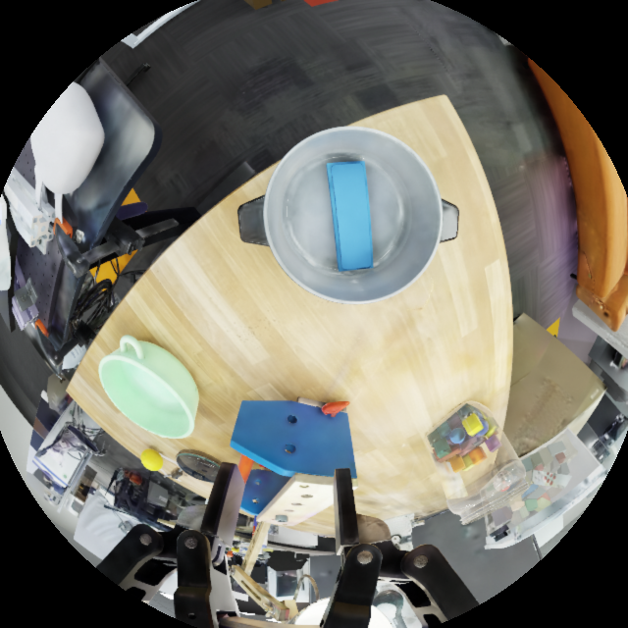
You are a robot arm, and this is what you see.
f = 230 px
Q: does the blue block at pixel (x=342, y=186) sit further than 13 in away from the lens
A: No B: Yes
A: A: No
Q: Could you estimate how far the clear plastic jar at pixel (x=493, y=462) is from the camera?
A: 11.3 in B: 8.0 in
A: B: 8.0 in
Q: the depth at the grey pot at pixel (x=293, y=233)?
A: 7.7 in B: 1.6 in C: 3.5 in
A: A: 7.7 in
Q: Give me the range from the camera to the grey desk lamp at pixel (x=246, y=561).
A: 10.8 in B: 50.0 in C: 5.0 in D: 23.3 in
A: A: 10.8 in
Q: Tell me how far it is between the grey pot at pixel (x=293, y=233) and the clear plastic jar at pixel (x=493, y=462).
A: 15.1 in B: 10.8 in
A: A: 15.1 in
